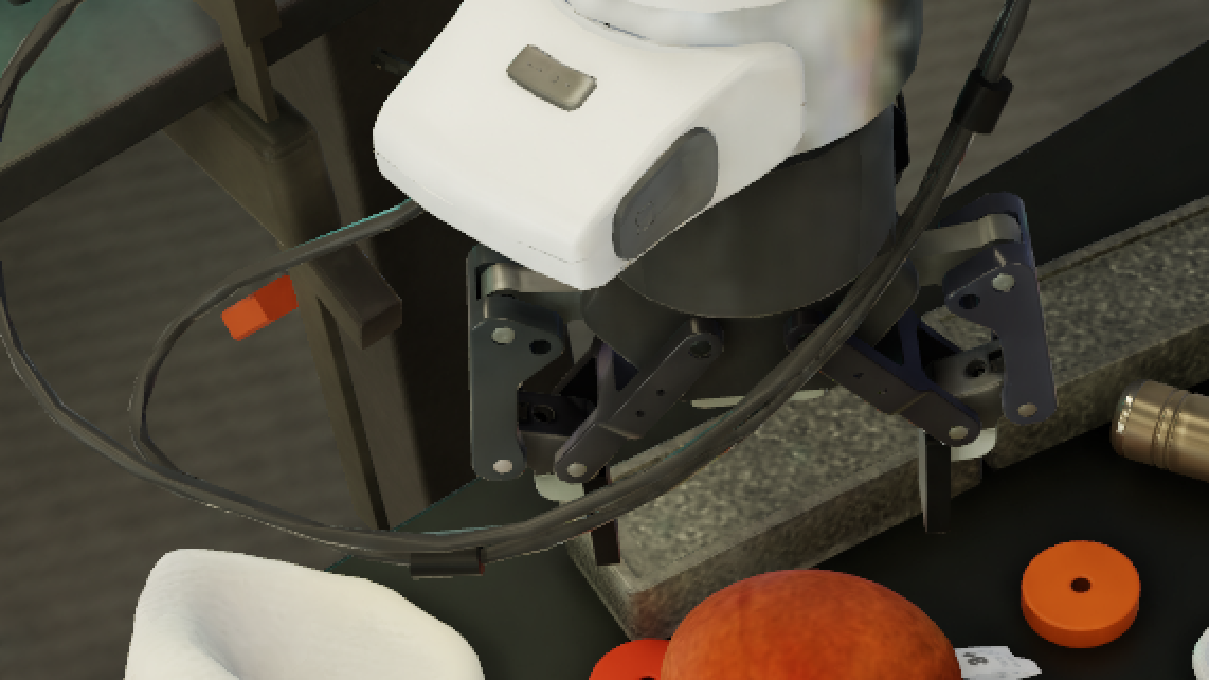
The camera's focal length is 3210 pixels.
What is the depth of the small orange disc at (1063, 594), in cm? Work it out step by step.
Physical size ≈ 3.5 cm
Edges: (1020, 594), (1138, 594)
Size in the image = 1138 - 1020 = 118 px
Distance = focal length × physical size / size in the image = 3210 × 3.5 / 118 = 95.2 cm
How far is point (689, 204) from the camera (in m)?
0.703
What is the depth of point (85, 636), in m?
1.970
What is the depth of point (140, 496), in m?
2.039
